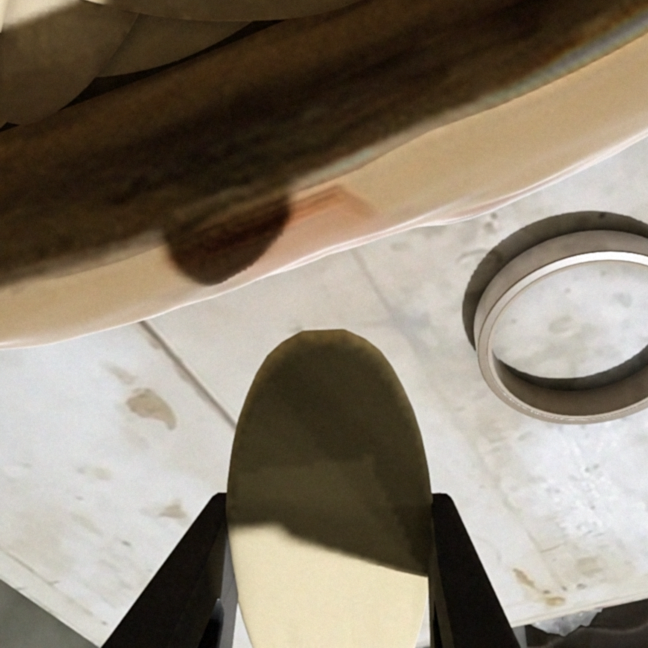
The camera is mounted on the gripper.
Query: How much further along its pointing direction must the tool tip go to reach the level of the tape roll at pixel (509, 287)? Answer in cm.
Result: 14.7 cm
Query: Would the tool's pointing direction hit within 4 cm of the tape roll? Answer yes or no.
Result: No
